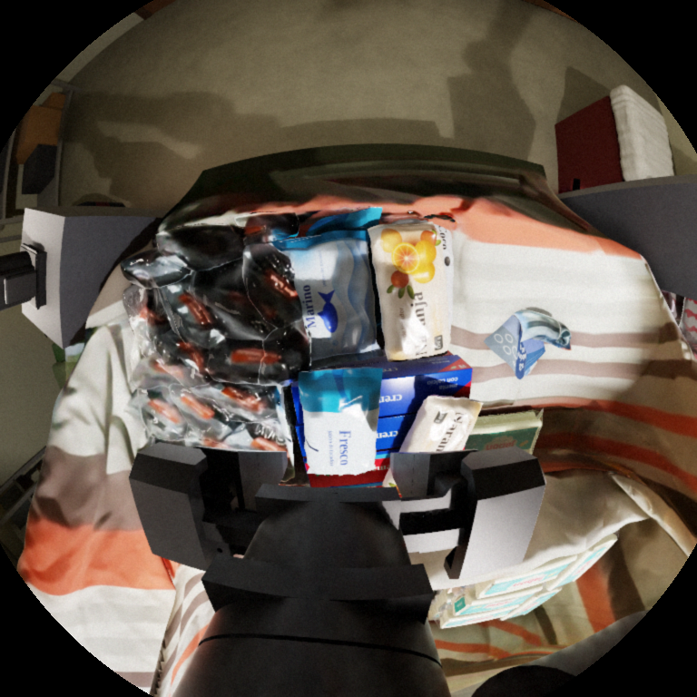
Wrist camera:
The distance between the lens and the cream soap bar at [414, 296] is 20.3 cm.
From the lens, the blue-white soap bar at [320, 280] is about 20.8 cm away.
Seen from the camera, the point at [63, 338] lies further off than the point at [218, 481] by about 7.2 cm.
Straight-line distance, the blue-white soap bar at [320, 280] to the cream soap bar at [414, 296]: 7.3 cm.
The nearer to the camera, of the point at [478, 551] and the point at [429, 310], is the point at [478, 551].
